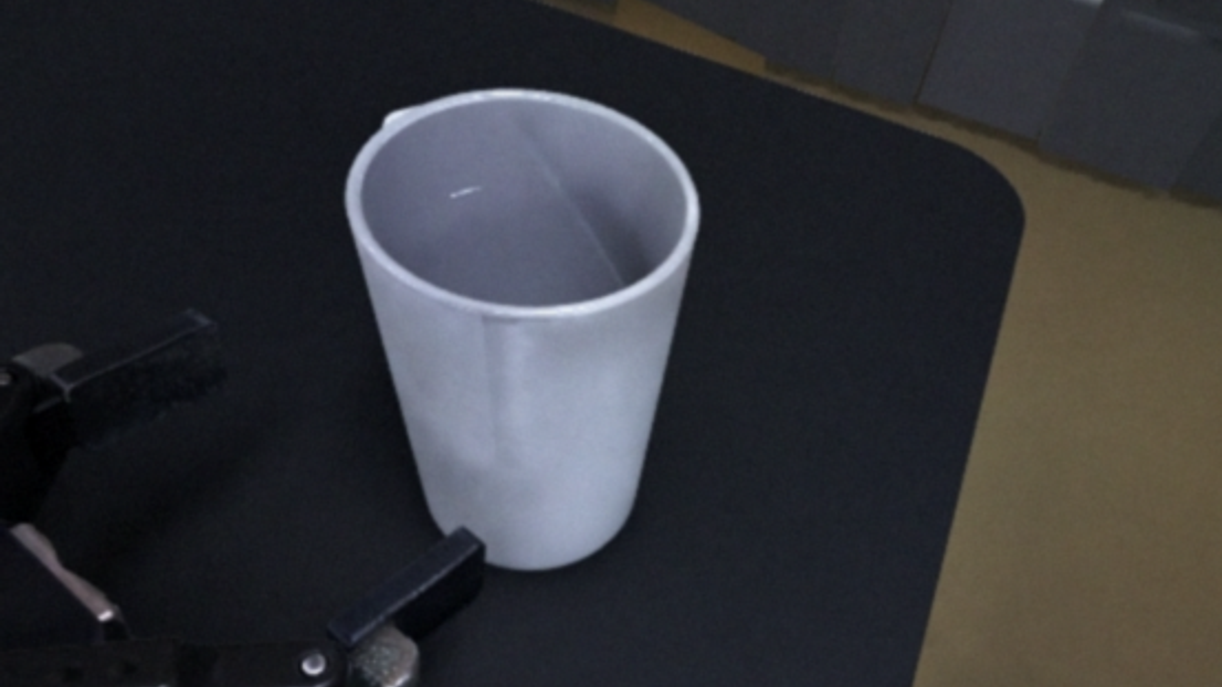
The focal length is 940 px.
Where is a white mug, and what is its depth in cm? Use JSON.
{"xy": [577, 226], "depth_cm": 28.1}
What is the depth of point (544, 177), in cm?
27.0
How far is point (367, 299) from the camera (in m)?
0.368
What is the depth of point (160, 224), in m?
0.375
